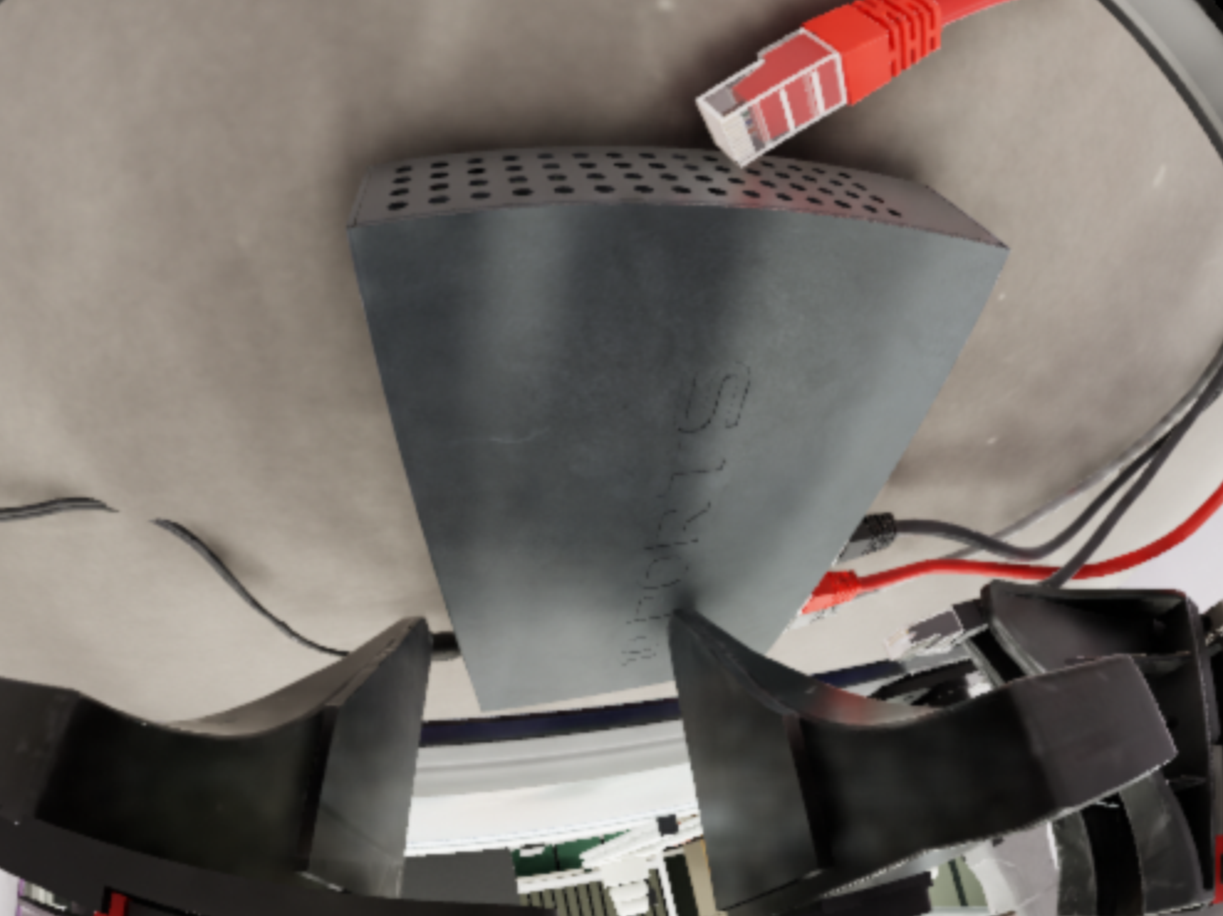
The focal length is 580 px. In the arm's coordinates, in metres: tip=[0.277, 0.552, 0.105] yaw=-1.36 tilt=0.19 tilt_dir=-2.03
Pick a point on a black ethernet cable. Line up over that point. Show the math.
Black ethernet cable: at (1192, 414)
Spot straight below the gripper: (536, 568)
Error right in the image: about 0.274 m
Error up in the image: about 0.045 m
Image right, in the arm's axes = (cos(yaw), sin(yaw)) = (cos(-1.36), sin(-1.36)) = (0.209, -0.978)
Image up, in the arm's axes = (-sin(yaw), cos(yaw)) = (0.978, 0.209)
Move = error right * image right + error up * image up = 0.274 * (0.209, -0.978) + 0.045 * (0.978, 0.209) = (0.101, -0.259) m
Target = tip + move = (0.277, 0.552) + (0.101, -0.259) = (0.378, 0.293) m
Length of the move = sqrt(0.101^2 + (-0.259)^2) = 0.278 m
Lined up before the move (within 0.02 m)? 0.278 >= 0.02, so no
